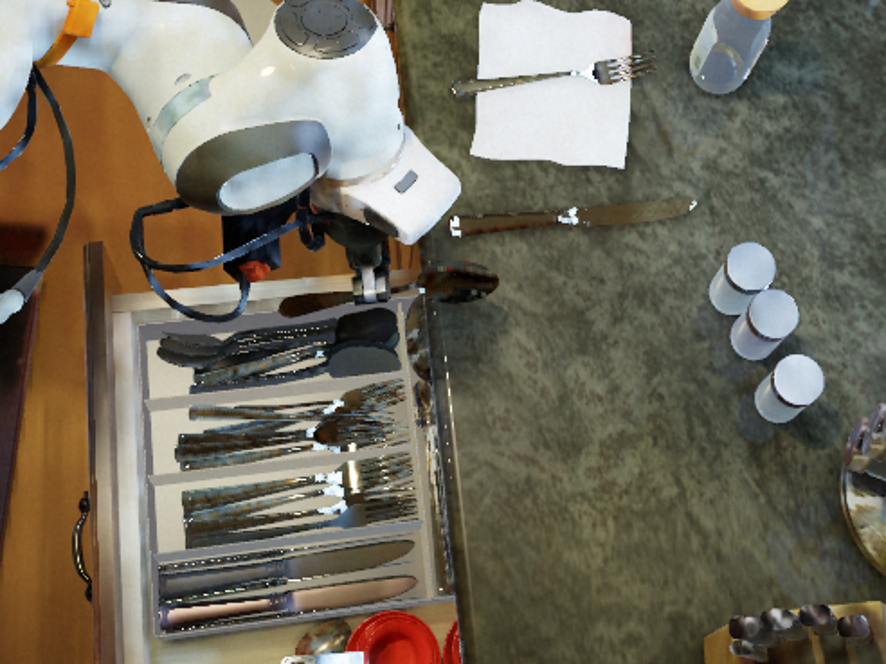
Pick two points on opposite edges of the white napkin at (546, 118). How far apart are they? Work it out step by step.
Real span ≈ 14.3 cm
Endpoints: (477, 114), (628, 124)
Apparent span = √((628 − 477)² + (124 − 114)²) = 151 px
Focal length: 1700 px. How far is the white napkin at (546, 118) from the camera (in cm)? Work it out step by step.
Distance from the camera = focal length × real span / apparent span = 1700 × 14.3 / 151 = 161.0 cm
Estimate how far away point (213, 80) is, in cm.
118.2
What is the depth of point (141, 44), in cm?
121.4
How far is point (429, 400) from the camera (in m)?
1.629
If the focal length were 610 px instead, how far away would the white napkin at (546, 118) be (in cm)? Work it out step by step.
Distance from the camera = focal length × real span / apparent span = 610 × 14.3 / 151 = 57.8 cm
